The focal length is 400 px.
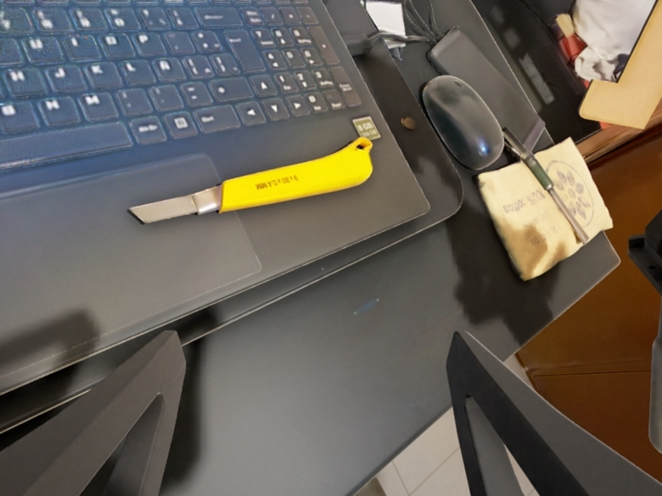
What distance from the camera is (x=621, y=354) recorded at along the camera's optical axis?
3.704 ft

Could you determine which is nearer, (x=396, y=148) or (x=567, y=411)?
(x=396, y=148)

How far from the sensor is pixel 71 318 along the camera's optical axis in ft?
0.58

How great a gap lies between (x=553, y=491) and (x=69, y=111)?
244 mm

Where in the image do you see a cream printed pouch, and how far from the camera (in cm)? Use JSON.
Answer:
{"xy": [519, 198], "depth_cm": 38.2}

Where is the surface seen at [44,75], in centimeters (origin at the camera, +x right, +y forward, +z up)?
(-14.8, 20.4, 8.9)

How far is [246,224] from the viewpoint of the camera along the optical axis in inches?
9.01

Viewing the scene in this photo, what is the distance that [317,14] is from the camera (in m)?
0.31

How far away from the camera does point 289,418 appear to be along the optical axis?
0.24 meters

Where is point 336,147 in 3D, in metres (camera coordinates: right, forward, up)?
(0.004, 0.278, 0.070)

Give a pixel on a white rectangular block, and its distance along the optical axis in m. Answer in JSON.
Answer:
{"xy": [377, 10], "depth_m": 0.370}

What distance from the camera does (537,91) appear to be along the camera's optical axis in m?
1.11

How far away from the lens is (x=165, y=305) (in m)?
0.20

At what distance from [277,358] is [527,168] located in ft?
1.05

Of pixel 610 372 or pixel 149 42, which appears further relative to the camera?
pixel 610 372

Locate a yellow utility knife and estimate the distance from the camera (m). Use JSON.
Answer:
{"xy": [252, 186], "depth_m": 0.225}

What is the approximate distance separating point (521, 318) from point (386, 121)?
208mm

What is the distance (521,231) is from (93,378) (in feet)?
1.15

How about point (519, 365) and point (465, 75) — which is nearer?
point (465, 75)

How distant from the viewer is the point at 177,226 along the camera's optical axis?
0.690 ft

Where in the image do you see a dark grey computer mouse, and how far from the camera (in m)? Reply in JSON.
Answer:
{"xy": [481, 134], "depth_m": 0.366}
